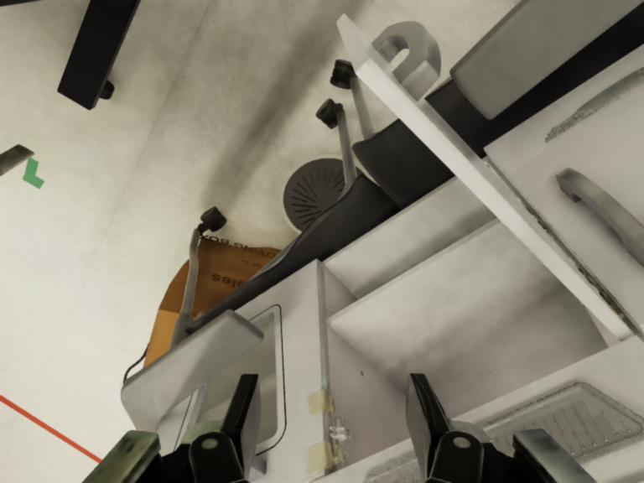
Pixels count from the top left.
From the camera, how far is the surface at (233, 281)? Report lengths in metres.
Looking through the camera, the surface at (233, 281) is about 1.034 meters away.
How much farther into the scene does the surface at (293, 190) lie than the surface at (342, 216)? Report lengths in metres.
The depth of the surface at (293, 190) exceeds that of the surface at (342, 216) by 0.488 meters.
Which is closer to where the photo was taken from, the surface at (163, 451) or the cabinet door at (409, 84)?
Of the surface at (163, 451) and the cabinet door at (409, 84), the one in front from the camera's view is the cabinet door at (409, 84).
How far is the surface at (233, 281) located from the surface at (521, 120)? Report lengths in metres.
Measured point to point, the surface at (233, 281) and the surface at (521, 120) are 0.704 meters apart.
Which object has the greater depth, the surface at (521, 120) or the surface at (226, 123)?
Between the surface at (226, 123) and the surface at (521, 120), the one that lies farther from the camera is the surface at (226, 123).
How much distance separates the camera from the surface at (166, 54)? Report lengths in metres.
The surface at (166, 54) appears at a camera distance of 0.929 meters.
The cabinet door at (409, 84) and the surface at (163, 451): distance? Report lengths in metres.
Taking depth into account, the cabinet door at (409, 84) and the surface at (163, 451) are 0.485 meters apart.
